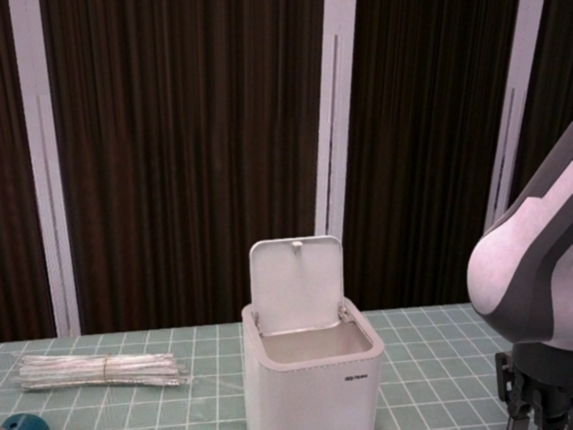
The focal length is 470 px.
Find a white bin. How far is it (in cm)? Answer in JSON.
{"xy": [302, 310], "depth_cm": 58.3}
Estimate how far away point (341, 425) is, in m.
0.508
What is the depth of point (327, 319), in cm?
59.3
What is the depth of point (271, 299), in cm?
57.1
